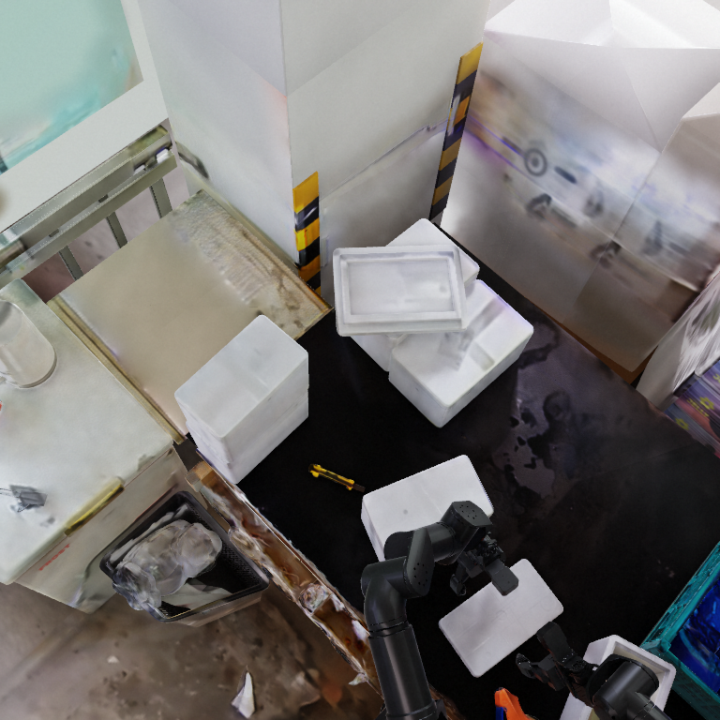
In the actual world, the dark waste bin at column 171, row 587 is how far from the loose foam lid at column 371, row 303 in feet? 3.4 feet.
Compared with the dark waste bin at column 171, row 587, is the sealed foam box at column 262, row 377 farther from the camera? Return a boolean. False
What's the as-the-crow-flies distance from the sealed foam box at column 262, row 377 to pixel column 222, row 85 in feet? 2.4 feet.
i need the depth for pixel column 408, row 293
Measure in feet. 6.8 feet.
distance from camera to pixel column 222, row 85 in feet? 6.4 feet.
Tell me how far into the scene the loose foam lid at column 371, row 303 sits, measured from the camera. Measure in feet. 6.7 feet.
